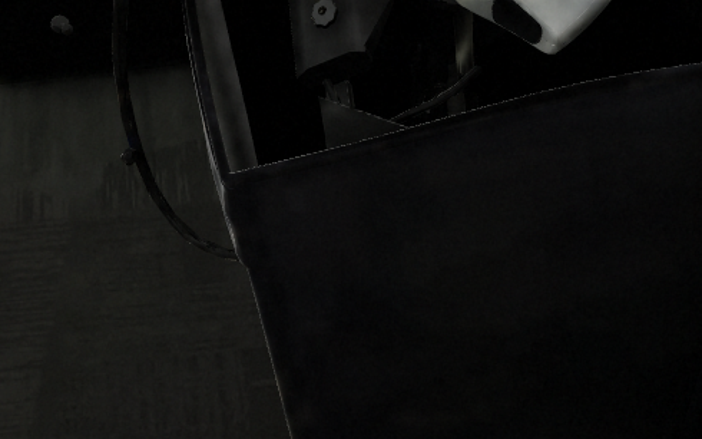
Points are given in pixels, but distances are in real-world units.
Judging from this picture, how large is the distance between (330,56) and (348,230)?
0.117 metres

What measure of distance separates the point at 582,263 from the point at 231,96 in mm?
238

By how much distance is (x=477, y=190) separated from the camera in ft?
2.440

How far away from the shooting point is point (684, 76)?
71.5 centimetres

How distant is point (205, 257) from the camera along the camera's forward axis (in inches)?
89.45

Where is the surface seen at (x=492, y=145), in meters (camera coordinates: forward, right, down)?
(0.724, 0.066, -0.035)

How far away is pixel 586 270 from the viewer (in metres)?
0.803

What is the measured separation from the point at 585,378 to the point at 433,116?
0.587 ft

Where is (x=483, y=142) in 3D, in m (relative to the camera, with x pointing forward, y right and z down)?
(0.721, 0.062, -0.036)

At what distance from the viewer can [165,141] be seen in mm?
2441

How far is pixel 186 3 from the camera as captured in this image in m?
0.799

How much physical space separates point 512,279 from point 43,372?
1428mm

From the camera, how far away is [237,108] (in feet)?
3.043

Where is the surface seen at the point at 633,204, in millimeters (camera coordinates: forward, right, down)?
(773, 142, -7)

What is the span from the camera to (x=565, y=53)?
1.114 meters

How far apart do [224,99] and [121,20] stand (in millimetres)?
89

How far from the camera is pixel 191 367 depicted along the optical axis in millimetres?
2129
